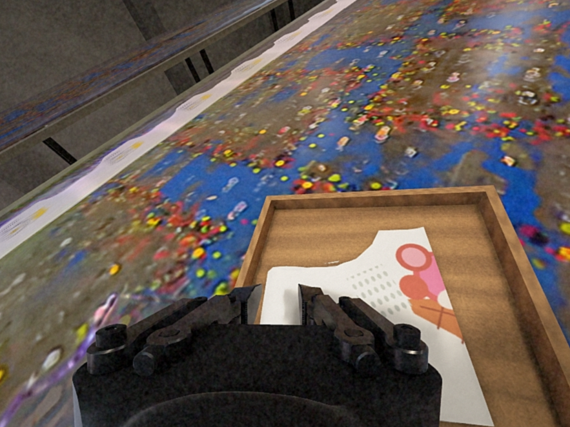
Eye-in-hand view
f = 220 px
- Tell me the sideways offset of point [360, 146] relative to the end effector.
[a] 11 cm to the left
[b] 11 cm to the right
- [b] 11 cm to the right
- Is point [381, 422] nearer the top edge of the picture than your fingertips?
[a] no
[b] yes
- [a] no
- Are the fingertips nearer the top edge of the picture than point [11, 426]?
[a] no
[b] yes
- [b] yes
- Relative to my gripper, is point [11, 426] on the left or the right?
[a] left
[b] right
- [a] left
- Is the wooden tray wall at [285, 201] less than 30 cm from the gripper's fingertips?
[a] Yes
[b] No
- [a] Yes
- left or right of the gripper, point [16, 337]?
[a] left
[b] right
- [a] left
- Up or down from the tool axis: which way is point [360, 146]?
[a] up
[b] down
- [a] up
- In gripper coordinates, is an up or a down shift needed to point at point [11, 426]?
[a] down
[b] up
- [a] down
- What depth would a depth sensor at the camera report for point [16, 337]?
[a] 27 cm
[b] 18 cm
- [a] 27 cm
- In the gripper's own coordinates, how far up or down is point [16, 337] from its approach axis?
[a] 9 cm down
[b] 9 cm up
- [a] 9 cm down
